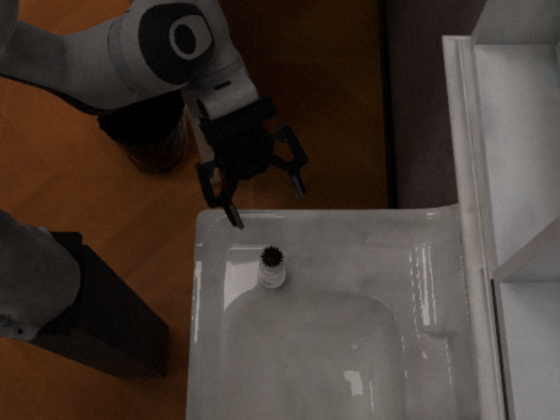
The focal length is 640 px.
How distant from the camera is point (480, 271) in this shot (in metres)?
0.659

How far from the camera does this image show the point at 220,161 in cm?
83.8

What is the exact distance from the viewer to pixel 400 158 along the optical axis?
188.2 centimetres

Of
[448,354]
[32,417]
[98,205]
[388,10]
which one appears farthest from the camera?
[388,10]

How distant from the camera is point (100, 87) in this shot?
727 mm

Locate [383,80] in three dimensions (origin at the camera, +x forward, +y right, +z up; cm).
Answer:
(208.7, 33.8, 42.3)

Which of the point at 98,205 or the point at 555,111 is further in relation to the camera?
the point at 98,205

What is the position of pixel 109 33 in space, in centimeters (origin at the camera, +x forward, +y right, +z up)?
(70.1, -18.4, 19.1)

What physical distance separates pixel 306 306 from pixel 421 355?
21.5 centimetres

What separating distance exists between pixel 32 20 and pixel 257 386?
1654 millimetres

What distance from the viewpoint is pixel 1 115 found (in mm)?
2088

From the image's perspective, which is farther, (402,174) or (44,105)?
(44,105)

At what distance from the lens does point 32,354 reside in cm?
182.7

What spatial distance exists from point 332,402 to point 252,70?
1.283 m

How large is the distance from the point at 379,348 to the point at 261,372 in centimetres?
21.5

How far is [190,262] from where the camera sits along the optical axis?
1.915 m

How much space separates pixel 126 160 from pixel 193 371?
1131 millimetres

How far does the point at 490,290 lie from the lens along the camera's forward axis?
25.36 inches

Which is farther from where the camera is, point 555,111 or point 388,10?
point 388,10

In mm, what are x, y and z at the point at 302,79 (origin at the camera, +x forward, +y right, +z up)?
(2127, 75, 433)

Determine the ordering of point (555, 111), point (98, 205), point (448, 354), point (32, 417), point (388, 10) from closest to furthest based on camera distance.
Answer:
point (555, 111) < point (448, 354) < point (32, 417) < point (98, 205) < point (388, 10)

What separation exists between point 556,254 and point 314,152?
1522 mm

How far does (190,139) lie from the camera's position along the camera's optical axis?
6.741ft
